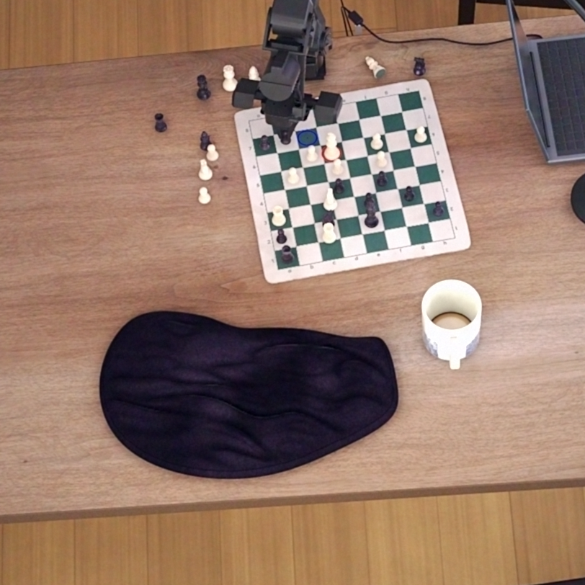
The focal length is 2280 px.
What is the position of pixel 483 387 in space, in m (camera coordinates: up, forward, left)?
(-0.158, 3.792, -0.317)

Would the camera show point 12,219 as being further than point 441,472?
Yes

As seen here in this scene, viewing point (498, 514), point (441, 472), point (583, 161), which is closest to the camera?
point (441, 472)

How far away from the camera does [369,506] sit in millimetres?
4501

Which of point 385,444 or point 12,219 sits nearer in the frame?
point 385,444

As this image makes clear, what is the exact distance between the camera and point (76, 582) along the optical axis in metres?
4.456

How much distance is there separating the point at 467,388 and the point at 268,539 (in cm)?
83.1

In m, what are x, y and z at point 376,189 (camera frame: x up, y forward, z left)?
(0.179, 3.980, -0.146)

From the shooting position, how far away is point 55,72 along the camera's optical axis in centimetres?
413.7

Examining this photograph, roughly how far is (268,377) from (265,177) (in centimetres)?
41.6

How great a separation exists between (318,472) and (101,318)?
472 millimetres

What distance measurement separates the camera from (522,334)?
3.835 meters

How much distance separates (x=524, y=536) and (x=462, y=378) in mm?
752

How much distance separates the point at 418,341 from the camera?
383.9cm

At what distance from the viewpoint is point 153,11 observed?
5.095 meters

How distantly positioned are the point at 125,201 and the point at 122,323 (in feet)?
0.791

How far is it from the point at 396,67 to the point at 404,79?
0.099 ft

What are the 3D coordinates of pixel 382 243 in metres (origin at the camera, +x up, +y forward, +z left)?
(0.084, 3.928, -0.156)

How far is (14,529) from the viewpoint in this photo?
451.6 centimetres

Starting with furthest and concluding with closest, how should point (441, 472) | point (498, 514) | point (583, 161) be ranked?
point (498, 514) > point (583, 161) > point (441, 472)

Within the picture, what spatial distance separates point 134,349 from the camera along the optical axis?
3.812m

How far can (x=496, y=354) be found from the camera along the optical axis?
12.532 feet

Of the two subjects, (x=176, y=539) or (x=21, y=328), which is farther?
(x=176, y=539)
